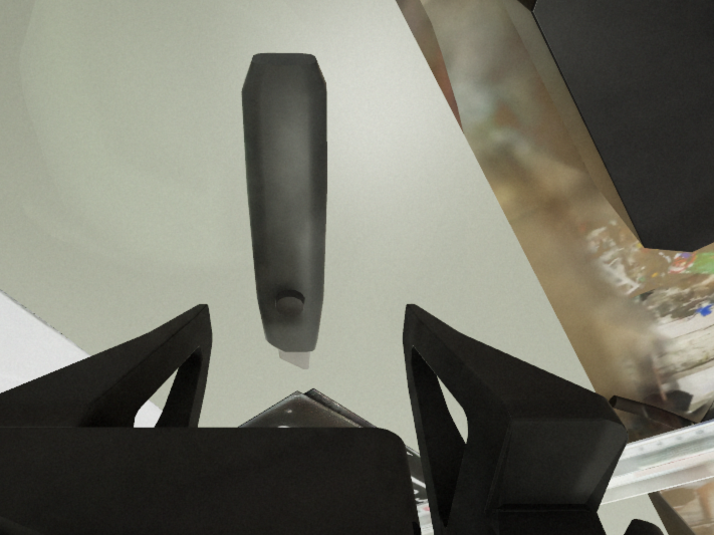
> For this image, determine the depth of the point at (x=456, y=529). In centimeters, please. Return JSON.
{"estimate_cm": 10.9}
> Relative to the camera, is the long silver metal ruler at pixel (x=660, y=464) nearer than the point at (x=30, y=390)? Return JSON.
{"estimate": false}
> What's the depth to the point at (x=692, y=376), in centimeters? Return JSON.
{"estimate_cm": 160.2}
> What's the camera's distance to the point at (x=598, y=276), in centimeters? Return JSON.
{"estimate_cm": 130.7}
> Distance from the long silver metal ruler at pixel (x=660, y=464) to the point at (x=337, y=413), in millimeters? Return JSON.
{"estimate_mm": 185}
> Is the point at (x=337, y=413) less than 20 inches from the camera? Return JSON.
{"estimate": true}
